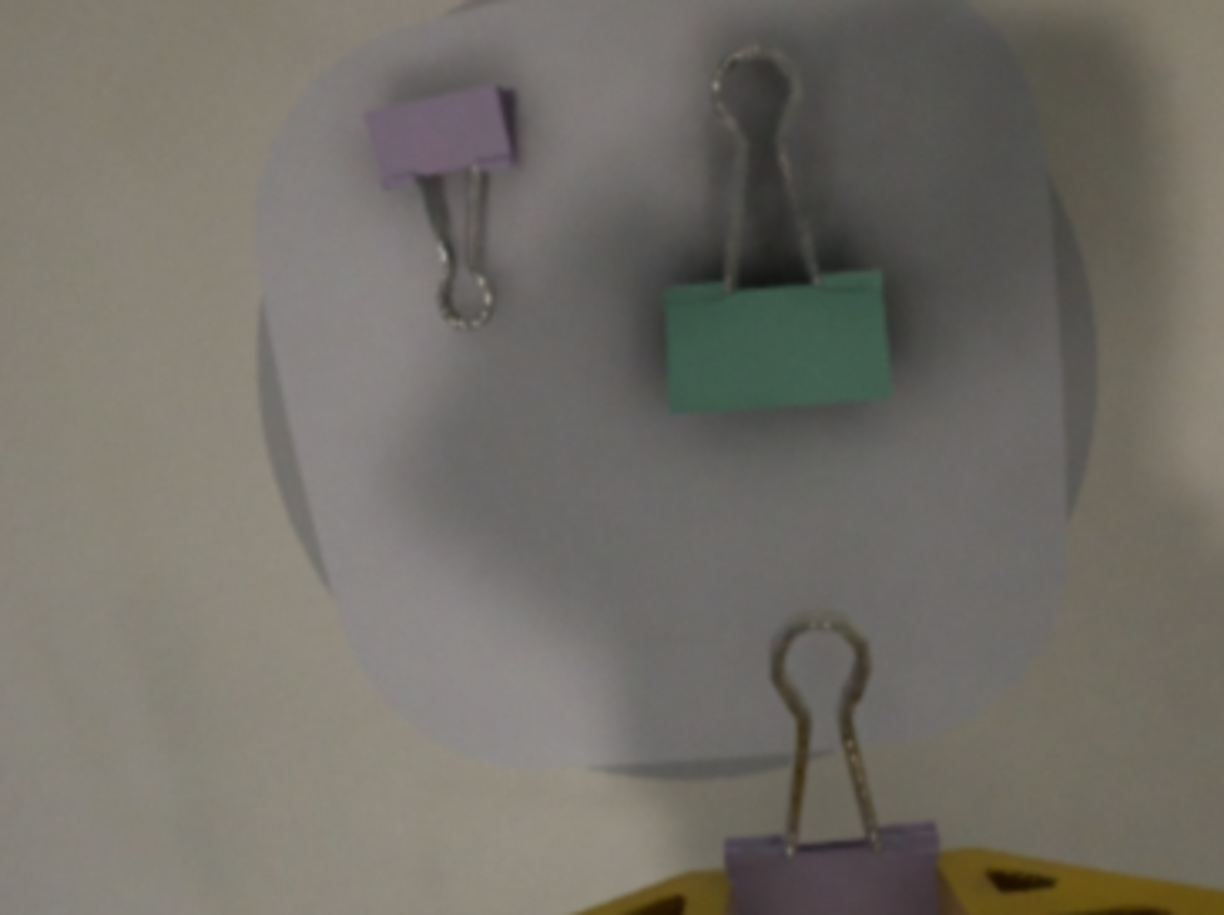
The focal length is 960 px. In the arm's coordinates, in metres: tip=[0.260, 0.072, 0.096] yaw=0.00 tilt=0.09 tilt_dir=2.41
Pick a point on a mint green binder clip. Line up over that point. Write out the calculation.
Mint green binder clip: pixel (759, 343)
Going straight down, the gripper lands at: (830, 656)
Error right in the picture ≈ -0.006 m
Error up in the picture ≈ 0.049 m
Picture right, in the arm's axes = (cos(yaw), sin(yaw)) = (cos(0.00), sin(0.00)) = (1.000, 0.000)
Picture up, in the arm's axes = (-sin(yaw), cos(yaw)) = (0.000, 1.000)
Move = error right * picture right + error up * picture up = -0.006 * (1.000, 0.000) + 0.049 * (0.000, 1.000) = (-0.006, 0.049) m
New position = tip + move = (0.260, 0.072) + (-0.006, 0.049) = (0.254, 0.121) m
Length of the move = sqrt((-0.006)^2 + 0.049^2) = 0.049 m
Lined up already (within 0.02 m)? 0.049 >= 0.02, so no
